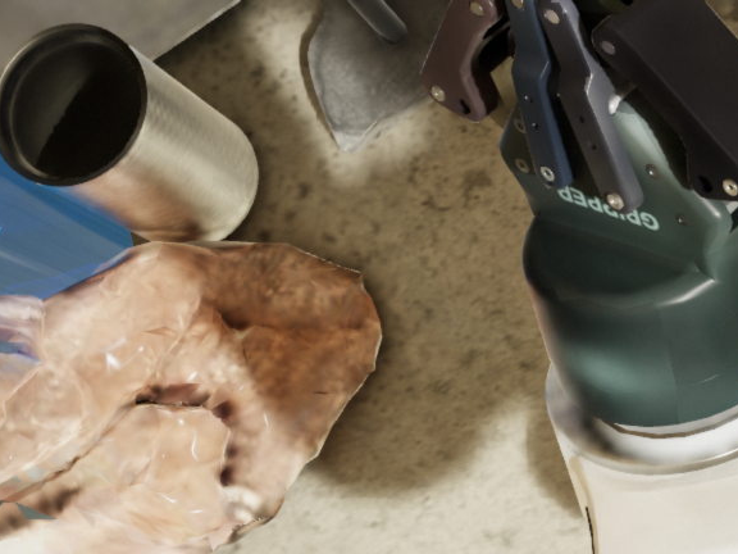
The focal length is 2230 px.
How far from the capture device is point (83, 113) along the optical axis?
1138mm

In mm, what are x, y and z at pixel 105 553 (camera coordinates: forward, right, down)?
(1153, -136, 143)

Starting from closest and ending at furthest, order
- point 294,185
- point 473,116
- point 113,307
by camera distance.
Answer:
1. point 473,116
2. point 113,307
3. point 294,185

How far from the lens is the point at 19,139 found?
1065 mm

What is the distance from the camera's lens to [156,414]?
1117mm

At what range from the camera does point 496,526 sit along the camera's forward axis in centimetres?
114.6

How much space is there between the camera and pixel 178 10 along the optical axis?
1.205 metres

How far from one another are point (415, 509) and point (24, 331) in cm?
23.2

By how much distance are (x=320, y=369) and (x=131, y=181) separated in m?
0.158

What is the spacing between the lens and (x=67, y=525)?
3.761 ft

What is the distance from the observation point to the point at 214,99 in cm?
121.9

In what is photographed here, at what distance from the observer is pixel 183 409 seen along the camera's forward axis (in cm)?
112.4

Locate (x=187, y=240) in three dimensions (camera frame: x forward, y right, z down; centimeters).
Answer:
(118.0, -9.6, -1.9)

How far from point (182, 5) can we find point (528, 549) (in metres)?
0.345

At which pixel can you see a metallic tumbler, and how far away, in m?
(71, 118), 1.127 m

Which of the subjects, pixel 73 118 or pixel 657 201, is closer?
pixel 657 201

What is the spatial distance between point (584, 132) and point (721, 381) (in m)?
0.086

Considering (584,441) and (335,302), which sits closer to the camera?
(584,441)
